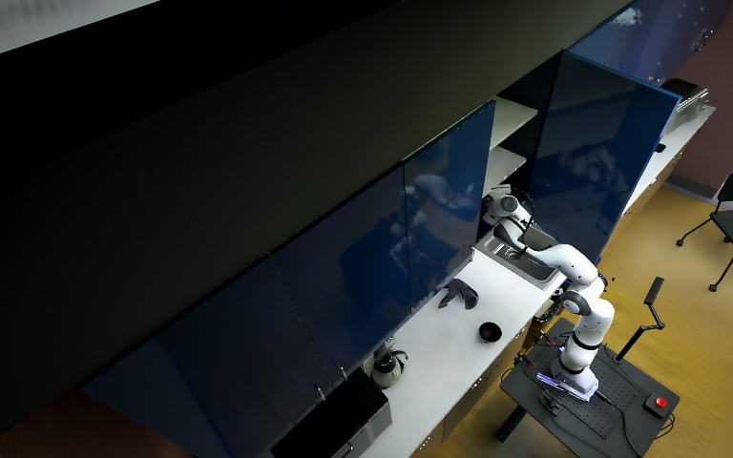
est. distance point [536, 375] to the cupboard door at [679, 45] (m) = 2.28
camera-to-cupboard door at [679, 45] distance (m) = 2.48
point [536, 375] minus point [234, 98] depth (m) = 1.40
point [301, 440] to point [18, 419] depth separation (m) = 0.93
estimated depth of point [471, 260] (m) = 1.77
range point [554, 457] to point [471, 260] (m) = 1.68
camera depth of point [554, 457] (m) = 2.49
